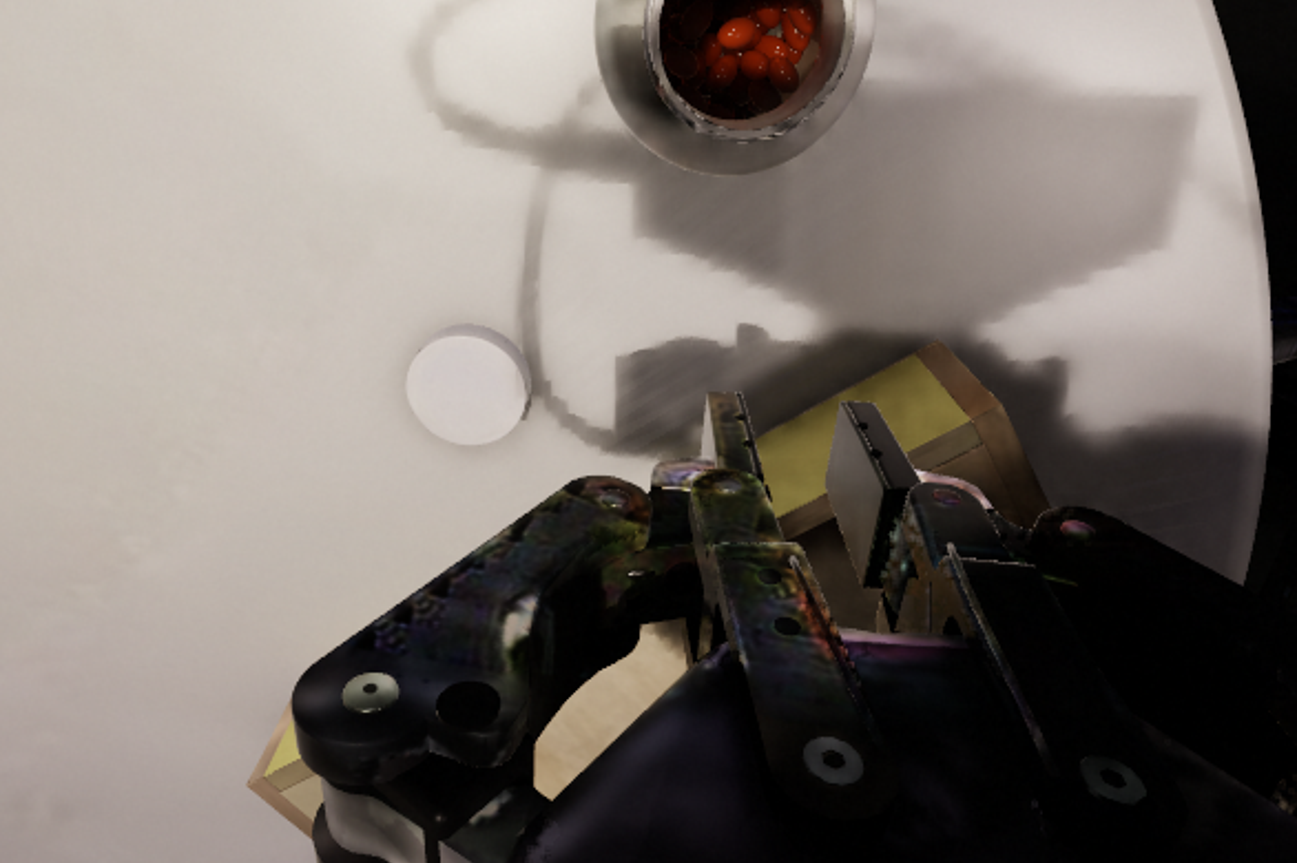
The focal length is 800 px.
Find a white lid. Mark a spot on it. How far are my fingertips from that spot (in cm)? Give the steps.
Where the fingertips would meet: pixel (784, 441), depth ≈ 17.1 cm
White lid: pixel (459, 383), depth ≈ 25.9 cm
Ahead = object depth - fingertip depth = 25.9 - 17.1 = 8.8 cm
Right of the fingertips ≈ -8.8 cm
Down from the fingertips ≈ -1.7 cm
Straight-line distance = √(ahead² + right² + down²) = √(8.8² + (-8.8)² + (-1.7)²) = 12.6 cm
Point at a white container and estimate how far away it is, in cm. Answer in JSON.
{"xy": [651, 14], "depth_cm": 13.5}
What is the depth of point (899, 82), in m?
0.228
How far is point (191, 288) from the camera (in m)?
0.257
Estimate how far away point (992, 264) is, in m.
0.251
